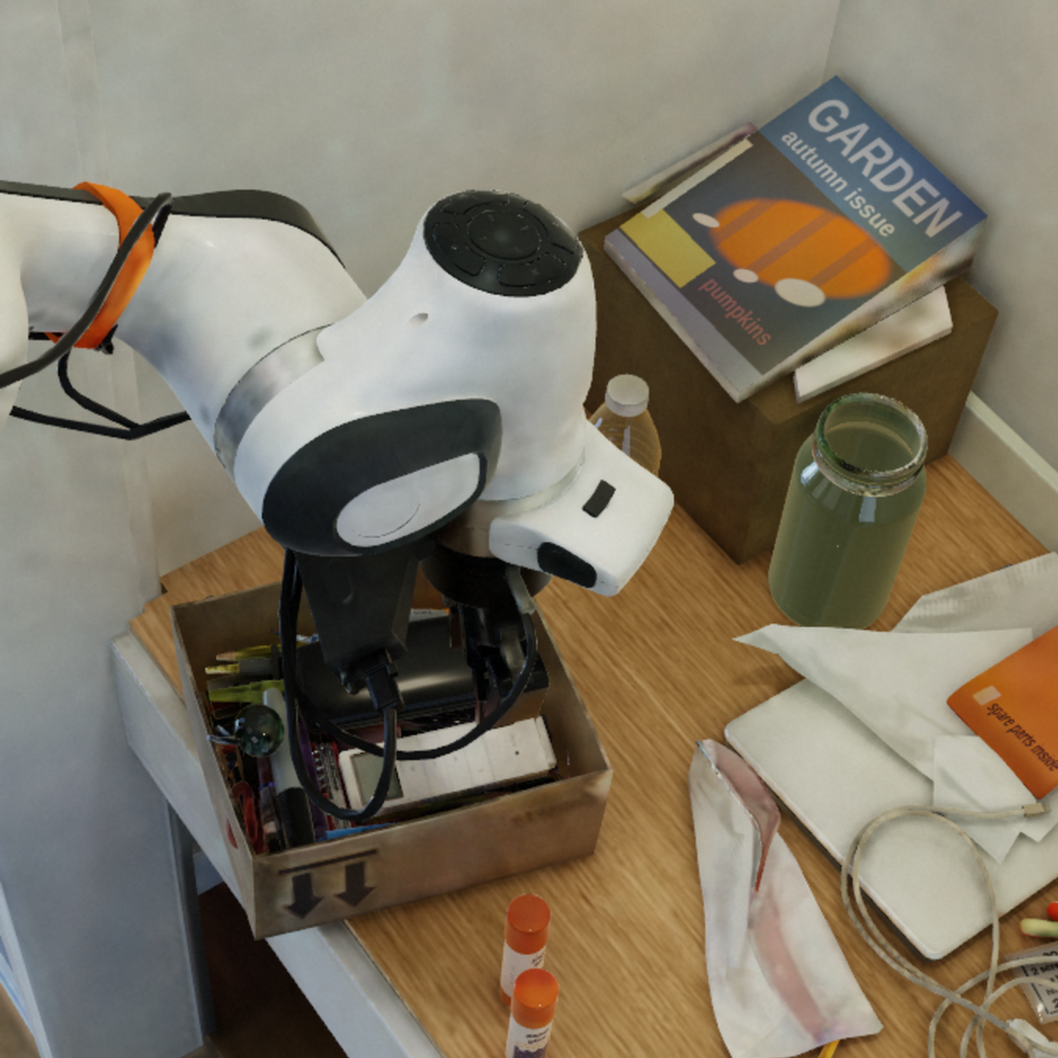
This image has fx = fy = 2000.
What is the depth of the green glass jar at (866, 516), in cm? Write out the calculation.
Real size ~ 8.9 cm
Edge pixels: (787, 497), (913, 528)
Size in the image = sqrt((913 - 787)**2 + (528 - 497)**2) = 130 px
Distance = focal length * real size / size in the image = 2000 * 8.9 / 130 = 136.9 cm
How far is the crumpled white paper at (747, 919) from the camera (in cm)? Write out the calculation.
Real size ~ 19.0 cm
Edge pixels: (689, 797), (811, 1050)
Size in the image = sqrt((811 - 689)**2 + (1050 - 797)**2) = 281 px
Distance = focal length * real size / size in the image = 2000 * 19.0 / 281 = 135.2 cm
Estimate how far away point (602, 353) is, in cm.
149.5
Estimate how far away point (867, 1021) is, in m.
1.26
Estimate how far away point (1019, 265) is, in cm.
142.3
